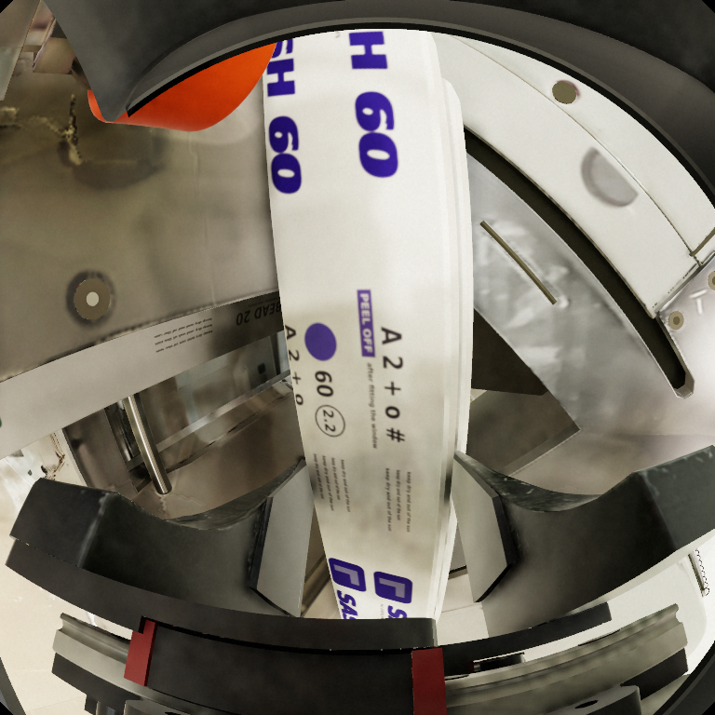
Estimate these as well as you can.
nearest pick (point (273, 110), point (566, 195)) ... Point (273, 110)
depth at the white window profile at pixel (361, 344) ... 10.5 centimeters
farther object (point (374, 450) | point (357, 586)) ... Point (357, 586)
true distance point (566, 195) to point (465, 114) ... 6.0 centimeters
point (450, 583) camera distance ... 22.1 centimeters
